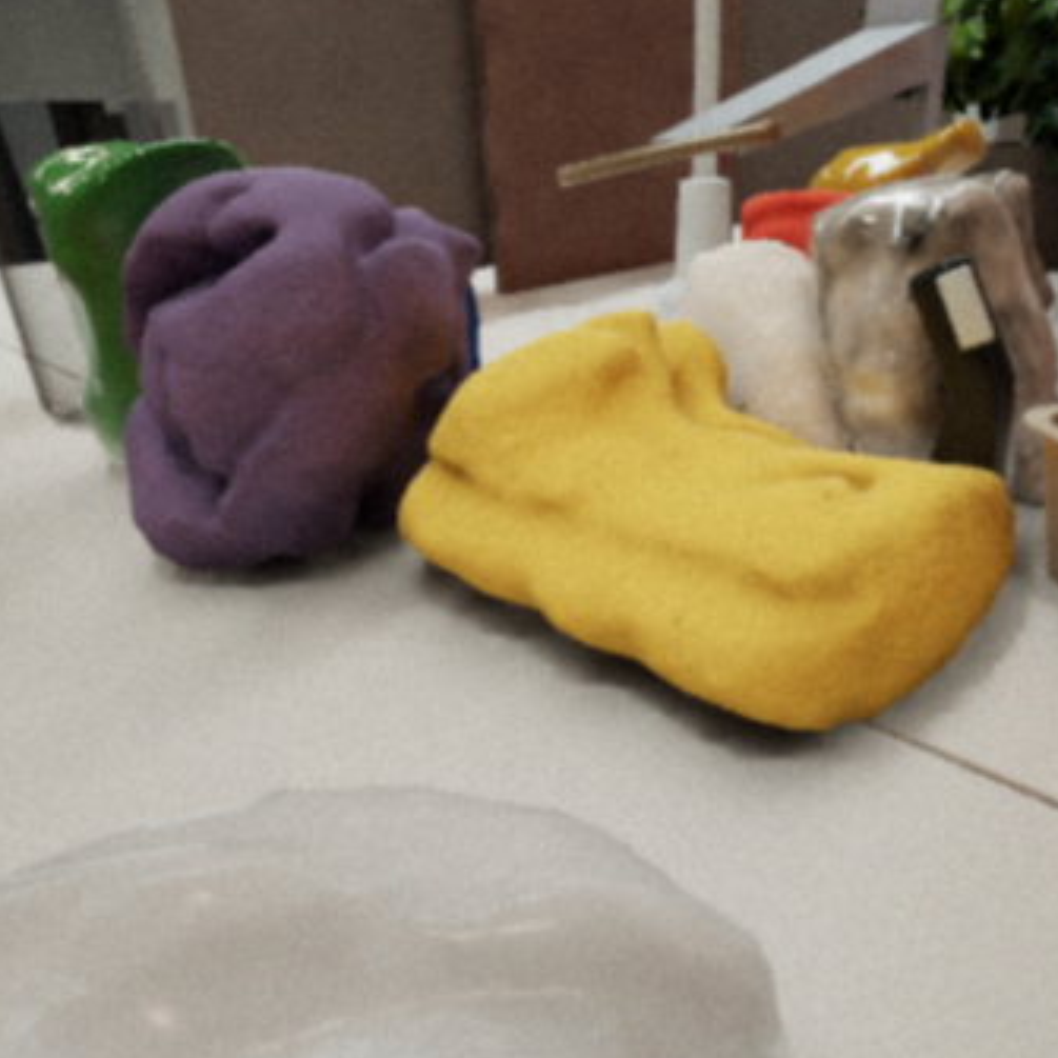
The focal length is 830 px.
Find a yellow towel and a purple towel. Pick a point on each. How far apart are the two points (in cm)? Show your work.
Yellow towel: pixel (560, 519), depth ≈ 20.3 cm
Purple towel: pixel (244, 462), depth ≈ 21.5 cm
Offset across the image ≈ 8.4 cm
Depth offset = 21.5 − 20.3 = 1.2 cm
Straight-line distance = √(offset across the image² + depth offset²) = √(8.4² + 1.2²) = 8.5 cm
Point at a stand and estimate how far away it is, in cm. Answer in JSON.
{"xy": [904, 7], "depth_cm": 47.8}
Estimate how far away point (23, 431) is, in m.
0.390
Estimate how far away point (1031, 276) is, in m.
0.296
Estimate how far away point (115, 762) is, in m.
0.172
